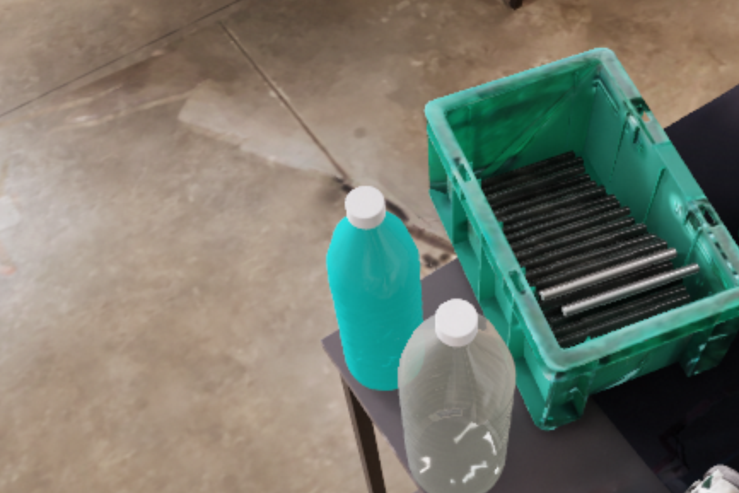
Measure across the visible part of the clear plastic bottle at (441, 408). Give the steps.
Physical span ~ 8.7 cm
Edge pixels: (401, 408), (511, 408)
Span in the image = 511 - 401 = 110 px
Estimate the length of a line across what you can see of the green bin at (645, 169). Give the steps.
Physical span ~ 32.3 cm
Edge pixels: (518, 73), (655, 369)
Span in the image = sqrt((655 - 518)**2 + (369 - 73)**2) = 326 px
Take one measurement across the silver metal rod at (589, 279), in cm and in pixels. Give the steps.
Physical span ~ 13.6 cm
Edge pixels: (541, 296), (675, 251)
Span in the image = sqrt((675 - 541)**2 + (296 - 251)**2) = 141 px
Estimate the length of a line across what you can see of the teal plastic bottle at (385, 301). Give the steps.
Physical span ~ 7.7 cm
Edge pixels: (334, 307), (421, 297)
Span in the image = sqrt((421 - 334)**2 + (307 - 297)**2) = 88 px
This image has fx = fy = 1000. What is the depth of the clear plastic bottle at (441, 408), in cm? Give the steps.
Distance = focal length * physical span / span in the image = 1000 * 8.7 / 110 = 79.1 cm
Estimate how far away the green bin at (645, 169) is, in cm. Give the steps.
Distance = focal length * physical span / span in the image = 1000 * 32.3 / 326 = 99.1 cm
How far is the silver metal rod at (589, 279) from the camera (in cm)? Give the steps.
Distance = focal length * physical span / span in the image = 1000 * 13.6 / 141 = 96.5 cm
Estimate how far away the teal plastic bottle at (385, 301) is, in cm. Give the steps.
Distance = focal length * physical span / span in the image = 1000 * 7.7 / 88 = 87.5 cm
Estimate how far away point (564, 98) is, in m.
1.051
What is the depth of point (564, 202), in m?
1.042
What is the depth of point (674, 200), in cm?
95.8
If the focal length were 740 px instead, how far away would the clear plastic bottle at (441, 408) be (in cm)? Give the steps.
Distance = focal length * physical span / span in the image = 740 * 8.7 / 110 = 58.5 cm
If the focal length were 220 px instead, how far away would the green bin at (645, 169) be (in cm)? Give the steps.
Distance = focal length * physical span / span in the image = 220 * 32.3 / 326 = 21.8 cm
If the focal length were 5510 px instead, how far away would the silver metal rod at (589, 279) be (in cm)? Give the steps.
Distance = focal length * physical span / span in the image = 5510 * 13.6 / 141 = 531.5 cm
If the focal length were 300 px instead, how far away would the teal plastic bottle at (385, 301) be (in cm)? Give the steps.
Distance = focal length * physical span / span in the image = 300 * 7.7 / 88 = 26.2 cm
